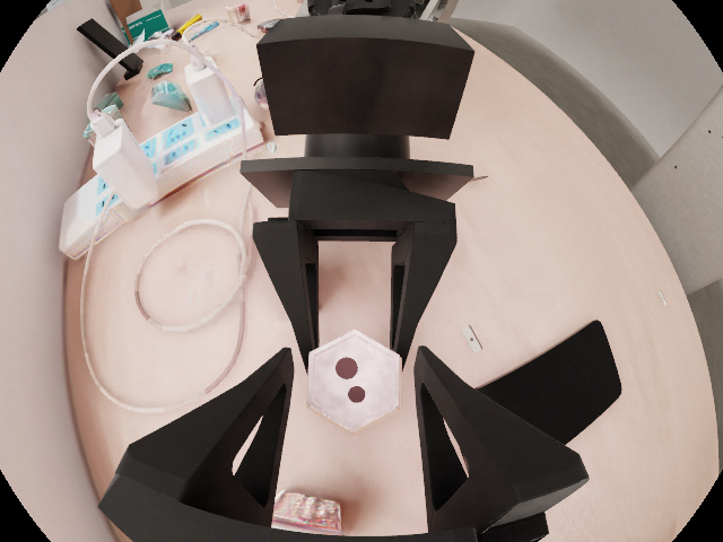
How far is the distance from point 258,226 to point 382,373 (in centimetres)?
8.1

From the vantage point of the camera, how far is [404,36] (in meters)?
0.041

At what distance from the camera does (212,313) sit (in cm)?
16.4

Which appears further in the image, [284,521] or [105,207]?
[105,207]

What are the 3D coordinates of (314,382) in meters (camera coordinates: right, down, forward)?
(-0.020, 0.049, 0.117)

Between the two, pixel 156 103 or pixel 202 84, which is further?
pixel 156 103

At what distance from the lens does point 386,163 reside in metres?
0.112

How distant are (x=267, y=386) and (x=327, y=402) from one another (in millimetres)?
43

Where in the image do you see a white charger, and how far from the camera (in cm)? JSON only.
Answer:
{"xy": [119, 167], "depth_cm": 13.5}

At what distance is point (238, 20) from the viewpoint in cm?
36.6

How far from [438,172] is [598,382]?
19.5 centimetres

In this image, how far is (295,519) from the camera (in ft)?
0.306

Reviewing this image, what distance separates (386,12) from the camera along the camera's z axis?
117 millimetres

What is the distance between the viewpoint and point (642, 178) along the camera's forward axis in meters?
0.245

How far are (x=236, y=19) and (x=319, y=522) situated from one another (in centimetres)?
70.1

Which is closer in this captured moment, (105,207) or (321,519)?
(321,519)

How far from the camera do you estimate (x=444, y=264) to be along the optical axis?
11.6 centimetres

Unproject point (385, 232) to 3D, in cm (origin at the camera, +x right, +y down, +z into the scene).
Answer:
(1.3, -2.2, 15.6)
